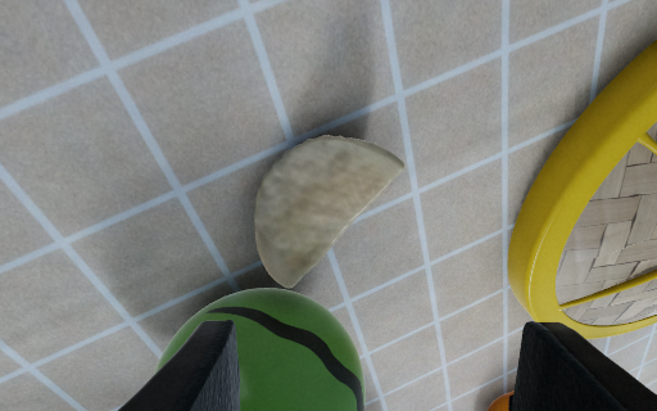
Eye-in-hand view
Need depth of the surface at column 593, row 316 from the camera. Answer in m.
0.317 m

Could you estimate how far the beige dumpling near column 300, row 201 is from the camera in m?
0.192 m

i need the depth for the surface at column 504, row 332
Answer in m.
0.335 m

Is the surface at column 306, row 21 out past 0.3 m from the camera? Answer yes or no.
no

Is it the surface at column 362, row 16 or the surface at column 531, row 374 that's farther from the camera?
the surface at column 362, row 16

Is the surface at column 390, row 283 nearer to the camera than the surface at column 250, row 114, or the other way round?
the surface at column 250, row 114

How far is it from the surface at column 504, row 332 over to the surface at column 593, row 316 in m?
0.047 m

